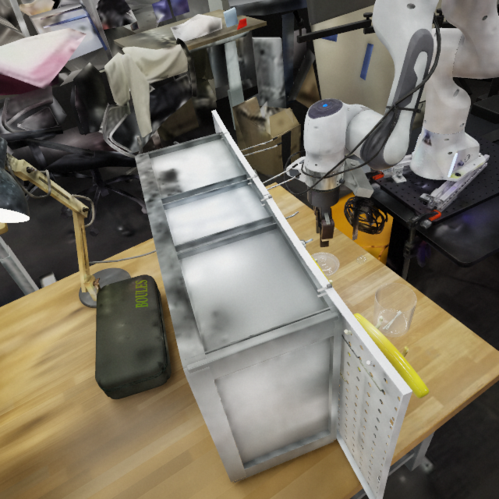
> Let me know the depth of the dark green case at pixel (118, 306). Measure in cm.
It's 101.1 centimetres away.
> The desk lamp at pixel (12, 203) — depth? Measure in cm.
About 75.9 centimetres from the camera.
> Do you know how wide the dark green case at pixel (118, 306) is? Measure in cm.
I'd say 16.0 centimetres.
> Given the pegboard at pixel (220, 212) and the clear jar at pixel (393, 320), return the one closer to the camera.
The pegboard is closer.
> What is the direct line distance between the pegboard at pixel (220, 212) and the dark green case at pixel (118, 306)? Measure in cm.
Close to 44.7 centimetres.
